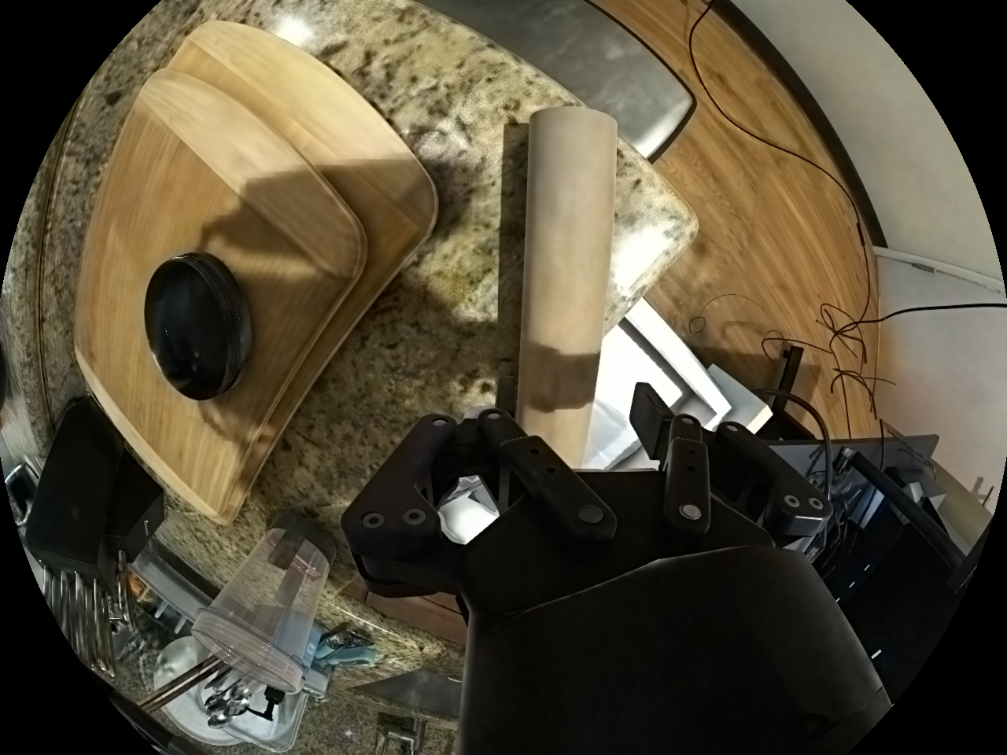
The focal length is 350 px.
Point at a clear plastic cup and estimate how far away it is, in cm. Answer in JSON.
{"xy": [247, 619], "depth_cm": 16.5}
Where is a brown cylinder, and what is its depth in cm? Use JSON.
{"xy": [581, 190], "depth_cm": 14.2}
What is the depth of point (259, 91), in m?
0.133
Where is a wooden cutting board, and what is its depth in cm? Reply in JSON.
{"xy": [252, 202], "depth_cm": 15.0}
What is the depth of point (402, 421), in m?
0.241
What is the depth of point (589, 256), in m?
0.155
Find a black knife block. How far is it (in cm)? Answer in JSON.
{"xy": [131, 514], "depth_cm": 23.2}
